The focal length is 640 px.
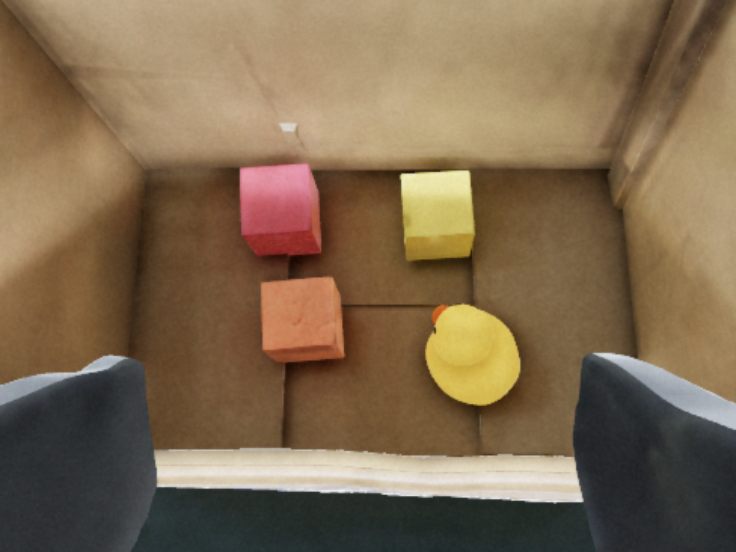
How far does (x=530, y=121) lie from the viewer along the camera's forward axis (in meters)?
0.32

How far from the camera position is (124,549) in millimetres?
84

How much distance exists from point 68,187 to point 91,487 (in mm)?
247

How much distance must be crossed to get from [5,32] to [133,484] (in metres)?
0.23

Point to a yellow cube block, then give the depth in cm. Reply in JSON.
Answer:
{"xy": [448, 205], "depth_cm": 32.0}

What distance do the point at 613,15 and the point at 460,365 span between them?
0.16m

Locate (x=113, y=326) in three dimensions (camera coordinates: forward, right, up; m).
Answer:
(0.330, -0.127, -0.026)

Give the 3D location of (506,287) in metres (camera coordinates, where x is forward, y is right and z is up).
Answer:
(0.338, 0.074, -0.006)

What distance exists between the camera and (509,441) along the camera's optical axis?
0.31 metres

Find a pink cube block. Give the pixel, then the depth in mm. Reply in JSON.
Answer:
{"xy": [272, 208], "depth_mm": 327}

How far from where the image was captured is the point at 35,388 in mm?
71

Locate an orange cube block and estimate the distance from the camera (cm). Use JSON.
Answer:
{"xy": [294, 325], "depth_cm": 30.7}

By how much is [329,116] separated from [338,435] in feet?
0.52

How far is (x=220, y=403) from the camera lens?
33.0cm

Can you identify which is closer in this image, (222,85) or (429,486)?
(429,486)

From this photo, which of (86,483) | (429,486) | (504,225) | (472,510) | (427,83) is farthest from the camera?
(504,225)

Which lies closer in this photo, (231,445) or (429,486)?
(429,486)

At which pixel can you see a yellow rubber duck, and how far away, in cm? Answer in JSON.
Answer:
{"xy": [472, 368], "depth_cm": 30.5}

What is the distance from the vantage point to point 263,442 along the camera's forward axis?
32.2 centimetres

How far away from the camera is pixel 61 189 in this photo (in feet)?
0.95

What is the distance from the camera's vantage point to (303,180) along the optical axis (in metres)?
0.33
